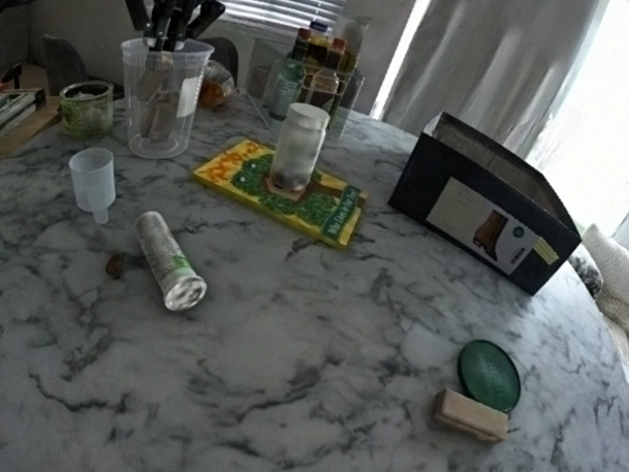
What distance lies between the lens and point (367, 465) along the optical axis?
167 millimetres

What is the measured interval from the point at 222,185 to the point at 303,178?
0.09 meters

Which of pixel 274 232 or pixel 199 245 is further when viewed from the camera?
pixel 274 232

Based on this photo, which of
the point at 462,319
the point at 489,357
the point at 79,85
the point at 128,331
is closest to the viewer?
the point at 128,331

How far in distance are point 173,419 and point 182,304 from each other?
8.7cm

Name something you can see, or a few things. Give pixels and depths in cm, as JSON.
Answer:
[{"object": "white jar", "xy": [286, 160], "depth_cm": 33.9}, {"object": "measuring cup", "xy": [85, 174], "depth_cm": 22.3}, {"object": "dark open box", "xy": [536, 241], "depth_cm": 34.2}, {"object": "yellow picture book", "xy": [314, 203], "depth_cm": 36.0}, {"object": "clear plastic bin", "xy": [273, 96], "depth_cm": 48.6}, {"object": "green round lid", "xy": [490, 381], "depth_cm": 23.9}]

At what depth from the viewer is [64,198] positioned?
9.92 inches

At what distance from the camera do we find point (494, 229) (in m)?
0.37

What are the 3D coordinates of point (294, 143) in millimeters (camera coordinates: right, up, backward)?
(-21, 101, -324)

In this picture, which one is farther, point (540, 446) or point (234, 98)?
point (234, 98)

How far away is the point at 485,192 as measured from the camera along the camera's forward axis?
0.35 metres

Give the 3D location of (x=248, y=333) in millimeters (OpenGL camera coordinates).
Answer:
(-50, -73, -222)

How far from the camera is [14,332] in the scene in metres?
0.14

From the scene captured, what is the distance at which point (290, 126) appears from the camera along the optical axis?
1.045ft

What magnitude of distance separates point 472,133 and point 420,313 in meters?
0.48

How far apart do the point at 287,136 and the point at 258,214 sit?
0.296 feet

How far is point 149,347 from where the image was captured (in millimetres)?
185

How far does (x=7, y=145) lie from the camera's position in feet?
1.04
